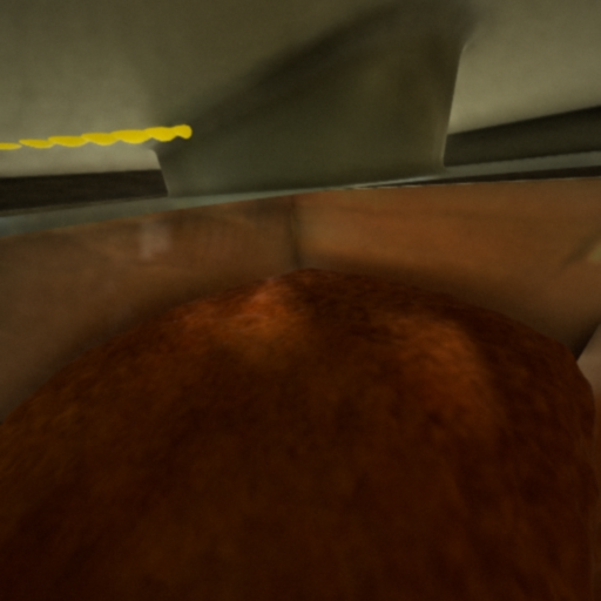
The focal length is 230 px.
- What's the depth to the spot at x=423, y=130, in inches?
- 0.7 inches
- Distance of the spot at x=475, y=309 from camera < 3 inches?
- yes
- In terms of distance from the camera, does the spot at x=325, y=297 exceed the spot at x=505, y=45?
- yes
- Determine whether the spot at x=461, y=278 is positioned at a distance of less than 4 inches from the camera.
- yes
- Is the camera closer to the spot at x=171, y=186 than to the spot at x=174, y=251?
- yes
